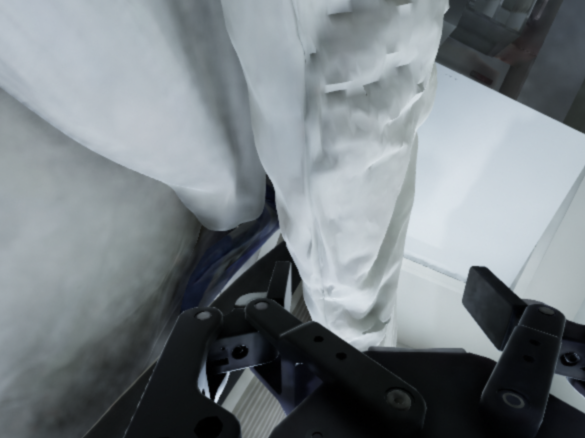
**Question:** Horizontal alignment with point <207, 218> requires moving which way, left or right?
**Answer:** left

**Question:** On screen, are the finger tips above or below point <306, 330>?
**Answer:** Above

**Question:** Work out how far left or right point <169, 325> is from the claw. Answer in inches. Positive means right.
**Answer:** -8.9

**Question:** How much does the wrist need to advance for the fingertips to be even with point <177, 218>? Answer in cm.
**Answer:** 11.6

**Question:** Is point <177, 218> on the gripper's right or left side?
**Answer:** left

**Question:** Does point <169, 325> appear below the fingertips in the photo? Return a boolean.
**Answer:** True

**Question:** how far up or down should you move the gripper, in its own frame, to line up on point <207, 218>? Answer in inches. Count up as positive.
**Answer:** -0.6

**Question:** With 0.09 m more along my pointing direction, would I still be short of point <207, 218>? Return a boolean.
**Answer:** True

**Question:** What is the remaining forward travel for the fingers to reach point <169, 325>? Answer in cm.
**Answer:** 19.8

